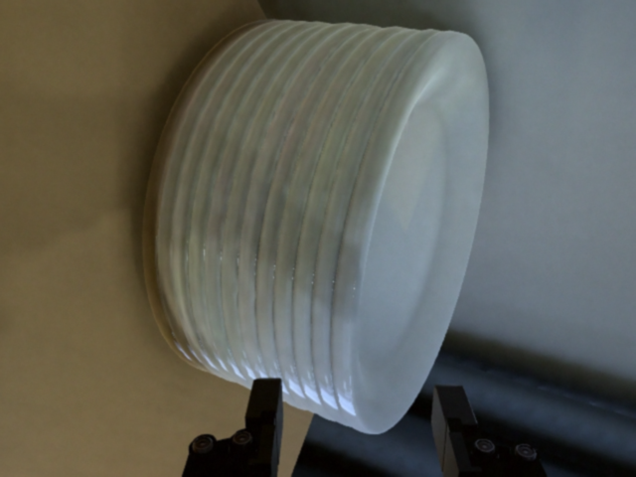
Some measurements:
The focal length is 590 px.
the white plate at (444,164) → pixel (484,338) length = 55.1 cm.
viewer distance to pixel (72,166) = 23.4 cm.
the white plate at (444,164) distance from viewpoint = 34.3 cm.
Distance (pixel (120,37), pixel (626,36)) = 22.5 cm.
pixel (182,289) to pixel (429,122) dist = 14.9 cm.
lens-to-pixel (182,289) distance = 25.2 cm.
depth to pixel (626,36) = 27.0 cm.
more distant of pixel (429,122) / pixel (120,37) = Pixel (429,122).
